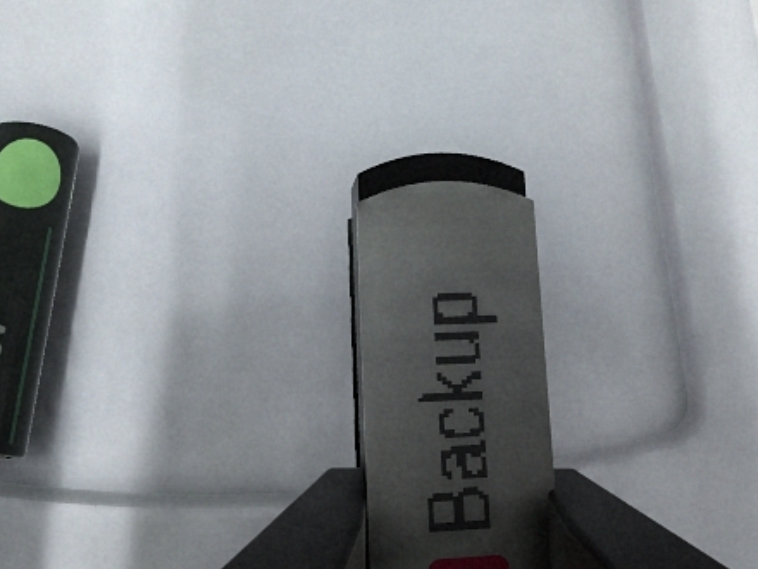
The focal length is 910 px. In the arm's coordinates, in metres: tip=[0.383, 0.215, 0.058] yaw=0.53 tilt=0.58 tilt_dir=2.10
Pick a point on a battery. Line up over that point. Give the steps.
Battery: at (14, 300)
Spot straight below the gripper: (421, 525)
Gap right in the picture ≈ -0.058 m
Gap up in the picture ≈ 0.029 m
Picture right, in the arm's axes = (cos(yaw), sin(yaw)) = (cos(0.53), sin(0.53)) = (0.863, 0.506)
Picture up, in the arm's axes = (-sin(yaw), cos(yaw)) = (-0.506, 0.863)
Move = gap right × picture right + gap up × picture up = -0.058 × (0.863, 0.506) + 0.029 × (-0.506, 0.863) = (-0.065, -0.004) m
Target = tip + move = (0.383, 0.215) + (-0.065, -0.004) = (0.318, 0.211) m
Distance to move = √((-0.065)² + (-0.004)²) = 0.065 m
Lined up already (within 0.02 m)? 0.065 ≥ 0.02, so no
